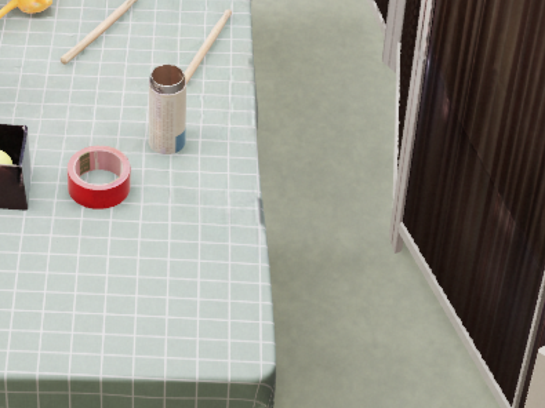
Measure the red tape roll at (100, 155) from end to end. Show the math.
Physical span ~ 10.4 cm
Endpoints: (67, 177), (130, 177)
Span in pixels = 130 - 67 = 63 px
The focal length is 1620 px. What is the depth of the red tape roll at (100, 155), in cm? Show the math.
Distance = focal length * physical span / span in pixels = 1620 * 10.4 / 63 = 267.4 cm
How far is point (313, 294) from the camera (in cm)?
349.9
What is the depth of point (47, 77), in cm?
292.5
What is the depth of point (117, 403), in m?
2.462
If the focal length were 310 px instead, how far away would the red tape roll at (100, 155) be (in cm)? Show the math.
Distance = focal length * physical span / span in pixels = 310 * 10.4 / 63 = 51.2 cm
